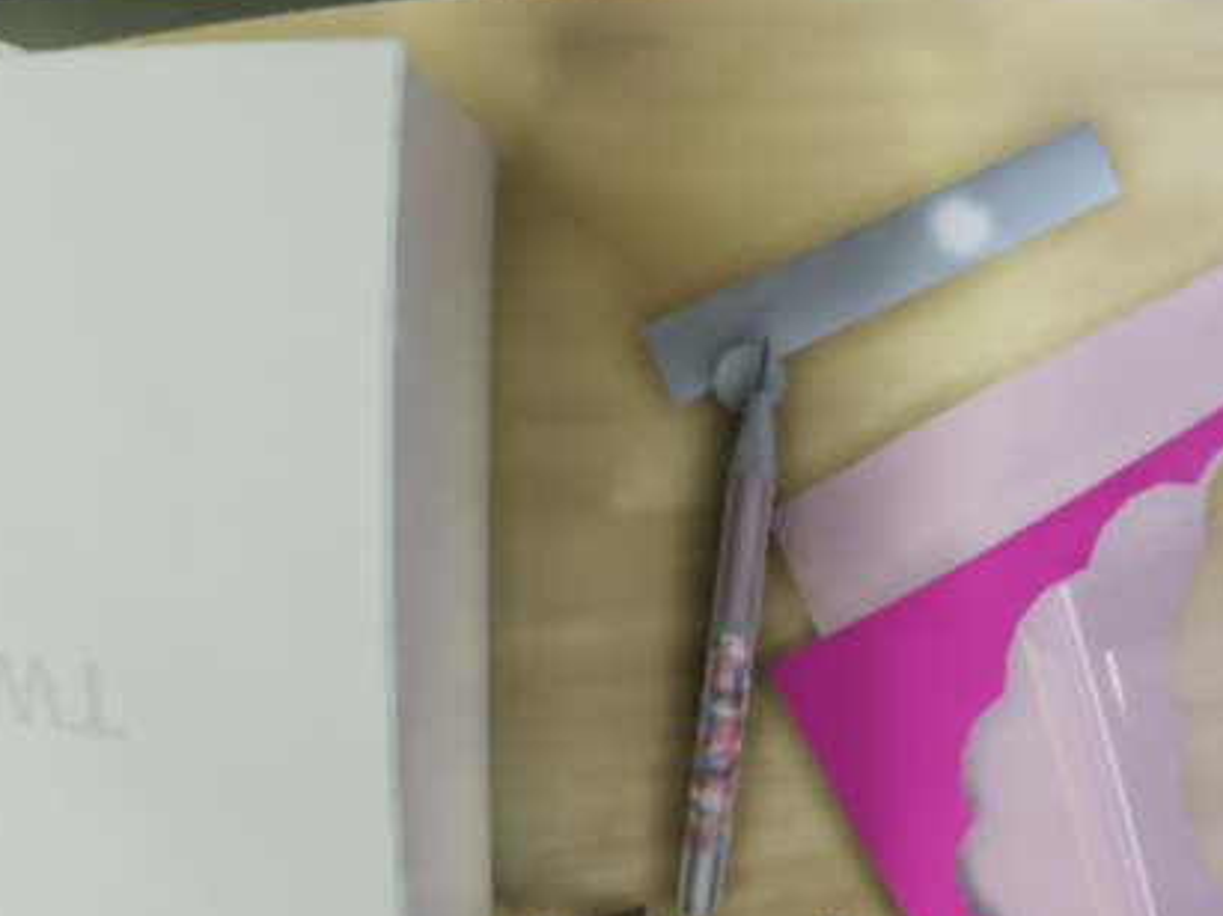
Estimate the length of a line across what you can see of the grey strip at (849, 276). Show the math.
True span ≈ 11.6 cm
Edges: (658, 367), (1106, 156)
Span in the image = √((1106 − 658)² + (367 − 156)²) = 495 px
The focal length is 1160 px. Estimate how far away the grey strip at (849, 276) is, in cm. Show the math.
Distance from the camera = focal length × true span ÷ span in the image = 1160 × 11.6 ÷ 495 = 27.2 cm
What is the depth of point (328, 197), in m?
0.154
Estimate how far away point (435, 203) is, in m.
0.191
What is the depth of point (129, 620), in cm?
15.6
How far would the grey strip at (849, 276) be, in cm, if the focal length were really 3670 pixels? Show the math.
Distance from the camera = focal length × true span ÷ span in the image = 3670 × 11.6 ÷ 495 = 86.0 cm
